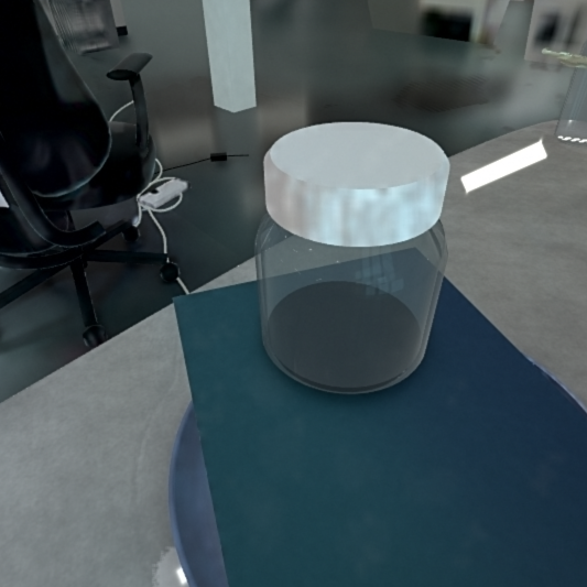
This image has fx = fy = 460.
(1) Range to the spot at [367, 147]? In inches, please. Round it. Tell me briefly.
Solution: It's 7 inches away.
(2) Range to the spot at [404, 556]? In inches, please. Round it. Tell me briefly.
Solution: It's 6 inches away.
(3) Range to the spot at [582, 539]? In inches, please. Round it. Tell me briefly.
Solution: It's 6 inches away.
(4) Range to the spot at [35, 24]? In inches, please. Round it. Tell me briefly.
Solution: It's 36 inches away.
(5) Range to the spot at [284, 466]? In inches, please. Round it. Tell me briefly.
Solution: It's 7 inches away.
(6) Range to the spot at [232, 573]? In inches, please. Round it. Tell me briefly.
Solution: It's 6 inches away.
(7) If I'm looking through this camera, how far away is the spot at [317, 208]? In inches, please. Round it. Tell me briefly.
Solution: Depth: 6 inches.
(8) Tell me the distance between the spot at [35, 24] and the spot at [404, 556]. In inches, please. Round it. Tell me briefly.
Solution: It's about 45 inches.
